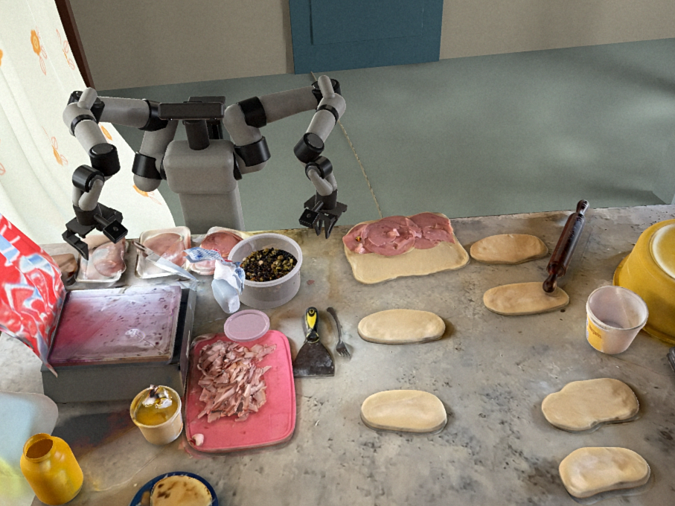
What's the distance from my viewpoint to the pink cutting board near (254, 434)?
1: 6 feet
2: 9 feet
1
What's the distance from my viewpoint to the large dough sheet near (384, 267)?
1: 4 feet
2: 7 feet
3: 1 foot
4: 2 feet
2
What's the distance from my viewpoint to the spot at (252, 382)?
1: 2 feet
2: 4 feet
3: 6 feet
3
